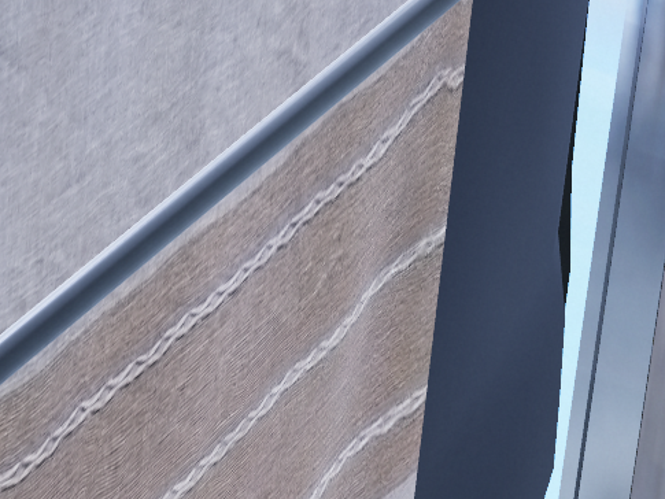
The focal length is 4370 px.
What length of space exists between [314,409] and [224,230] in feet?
0.783

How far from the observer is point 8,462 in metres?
2.213

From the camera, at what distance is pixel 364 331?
264.2 cm

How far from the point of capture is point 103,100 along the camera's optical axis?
7.168 feet

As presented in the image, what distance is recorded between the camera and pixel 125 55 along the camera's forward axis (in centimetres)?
219.4

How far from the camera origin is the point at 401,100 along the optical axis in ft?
8.447

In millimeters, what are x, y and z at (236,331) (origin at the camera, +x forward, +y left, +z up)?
(2438, 53, -45)

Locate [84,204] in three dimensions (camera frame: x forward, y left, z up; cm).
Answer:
(220.0, 12.5, 2.2)

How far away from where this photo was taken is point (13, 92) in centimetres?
208.8

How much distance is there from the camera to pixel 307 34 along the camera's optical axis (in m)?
2.413

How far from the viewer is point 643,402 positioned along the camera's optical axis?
13.991 ft

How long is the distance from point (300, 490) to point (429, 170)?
0.213 meters

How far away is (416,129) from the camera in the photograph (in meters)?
2.616

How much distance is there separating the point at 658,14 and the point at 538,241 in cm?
131.4

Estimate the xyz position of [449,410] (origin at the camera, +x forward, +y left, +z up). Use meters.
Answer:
(2.642, -0.070, -0.097)
